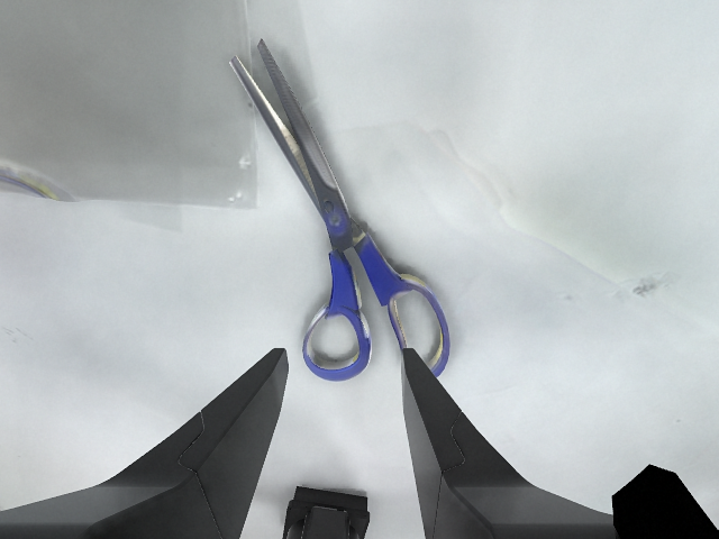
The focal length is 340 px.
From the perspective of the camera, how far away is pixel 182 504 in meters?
0.067

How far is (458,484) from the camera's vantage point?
6.3 cm

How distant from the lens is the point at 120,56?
0.158 m

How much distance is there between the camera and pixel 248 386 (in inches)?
3.81

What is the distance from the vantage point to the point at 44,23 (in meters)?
0.155

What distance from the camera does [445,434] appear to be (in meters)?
0.077

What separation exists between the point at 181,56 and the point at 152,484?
0.169 m

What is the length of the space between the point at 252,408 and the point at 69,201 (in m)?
0.177

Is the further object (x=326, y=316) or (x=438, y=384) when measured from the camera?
(x=326, y=316)

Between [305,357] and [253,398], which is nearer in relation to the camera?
[253,398]

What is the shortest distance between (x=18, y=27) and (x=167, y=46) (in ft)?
0.209

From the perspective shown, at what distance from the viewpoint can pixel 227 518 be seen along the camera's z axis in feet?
0.274

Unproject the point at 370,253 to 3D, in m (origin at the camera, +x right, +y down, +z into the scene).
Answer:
(0.006, -0.009, 0.179)

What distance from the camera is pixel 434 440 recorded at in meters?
0.075

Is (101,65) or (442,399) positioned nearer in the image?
(442,399)

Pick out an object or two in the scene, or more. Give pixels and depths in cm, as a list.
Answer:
- blue handled scissors [385, 277]: 18.4 cm

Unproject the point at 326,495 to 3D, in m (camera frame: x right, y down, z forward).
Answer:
(-0.025, 0.181, 0.270)

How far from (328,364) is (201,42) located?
0.181 meters
